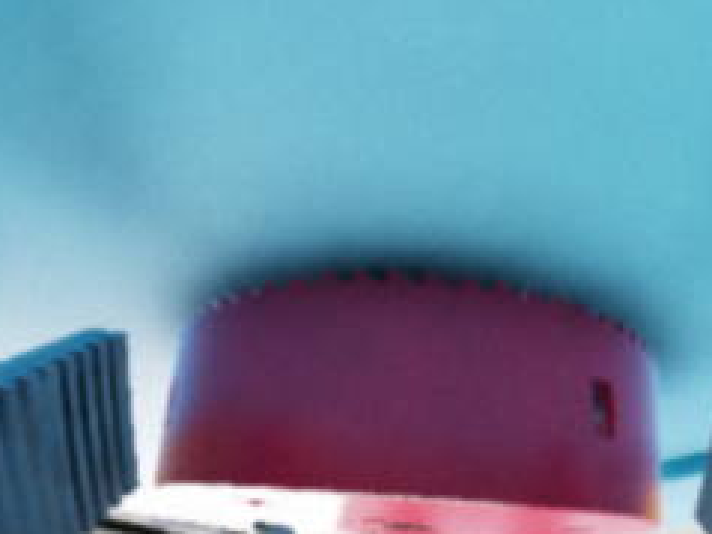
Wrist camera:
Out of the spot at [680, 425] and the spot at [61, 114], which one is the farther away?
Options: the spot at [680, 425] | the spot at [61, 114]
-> the spot at [680, 425]
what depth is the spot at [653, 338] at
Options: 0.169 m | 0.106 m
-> 0.106 m
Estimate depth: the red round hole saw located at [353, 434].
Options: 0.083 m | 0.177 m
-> 0.083 m
